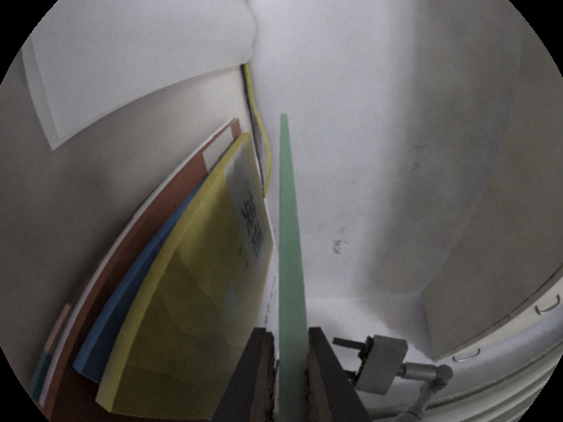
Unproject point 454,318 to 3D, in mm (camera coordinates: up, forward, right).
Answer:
(-327, 450, 532)

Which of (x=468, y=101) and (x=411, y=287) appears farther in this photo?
(x=411, y=287)

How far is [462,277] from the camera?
452 millimetres

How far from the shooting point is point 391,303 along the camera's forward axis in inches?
27.95

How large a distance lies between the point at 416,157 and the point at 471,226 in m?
0.303

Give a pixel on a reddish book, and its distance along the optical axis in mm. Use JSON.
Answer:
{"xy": [111, 276], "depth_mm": 71}

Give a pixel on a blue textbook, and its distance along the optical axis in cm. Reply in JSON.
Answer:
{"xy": [99, 345], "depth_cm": 5.0}

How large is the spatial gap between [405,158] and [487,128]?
21.6 centimetres

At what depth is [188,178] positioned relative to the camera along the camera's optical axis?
142 mm

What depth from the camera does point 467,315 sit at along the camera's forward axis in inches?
15.43

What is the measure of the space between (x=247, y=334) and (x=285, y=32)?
0.413 m

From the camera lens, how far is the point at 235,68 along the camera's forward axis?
26.7 centimetres

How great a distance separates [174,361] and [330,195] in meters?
0.417

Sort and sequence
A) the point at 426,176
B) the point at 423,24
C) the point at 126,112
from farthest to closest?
1. the point at 426,176
2. the point at 423,24
3. the point at 126,112

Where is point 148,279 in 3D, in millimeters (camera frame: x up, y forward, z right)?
(-32, 85, -63)

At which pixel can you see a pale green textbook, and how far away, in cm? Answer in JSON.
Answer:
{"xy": [290, 346], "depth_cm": 5.0}

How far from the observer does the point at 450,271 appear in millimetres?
520

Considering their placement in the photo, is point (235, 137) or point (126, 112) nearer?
point (126, 112)

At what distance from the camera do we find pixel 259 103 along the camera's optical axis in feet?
1.105

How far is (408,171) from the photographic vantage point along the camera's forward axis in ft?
1.265

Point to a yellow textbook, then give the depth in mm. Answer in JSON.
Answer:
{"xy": [175, 319], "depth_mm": 92}
